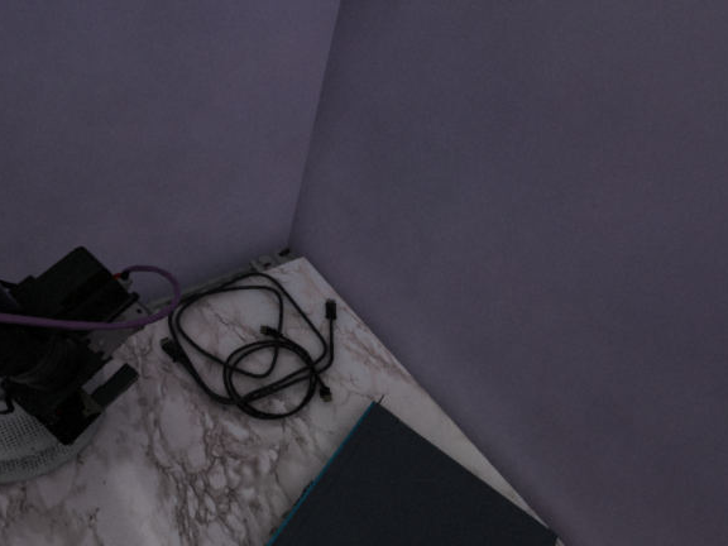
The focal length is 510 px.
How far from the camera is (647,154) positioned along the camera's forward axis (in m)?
0.48

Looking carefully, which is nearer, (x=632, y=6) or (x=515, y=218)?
(x=632, y=6)

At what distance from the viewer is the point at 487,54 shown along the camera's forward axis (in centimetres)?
56.3

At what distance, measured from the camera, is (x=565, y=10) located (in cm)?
49.2

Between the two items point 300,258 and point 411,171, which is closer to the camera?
point 411,171

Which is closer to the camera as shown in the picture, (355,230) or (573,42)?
(573,42)

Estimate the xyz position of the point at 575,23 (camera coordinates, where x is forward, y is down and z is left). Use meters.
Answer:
(0.489, -0.231, -0.194)

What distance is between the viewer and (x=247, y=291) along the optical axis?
2.890 feet

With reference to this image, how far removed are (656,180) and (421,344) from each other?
415 mm

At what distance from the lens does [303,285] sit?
3.041 feet

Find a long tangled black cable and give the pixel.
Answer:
[167,345]

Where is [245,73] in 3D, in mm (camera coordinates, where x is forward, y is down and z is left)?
(668, -266, 159)

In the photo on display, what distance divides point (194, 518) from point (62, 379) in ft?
0.83

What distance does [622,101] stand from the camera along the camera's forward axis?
48.4 centimetres

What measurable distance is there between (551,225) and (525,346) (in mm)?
168

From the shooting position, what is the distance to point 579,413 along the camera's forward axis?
0.64 metres

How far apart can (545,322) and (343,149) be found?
1.268 feet

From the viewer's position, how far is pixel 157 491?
24.53 inches
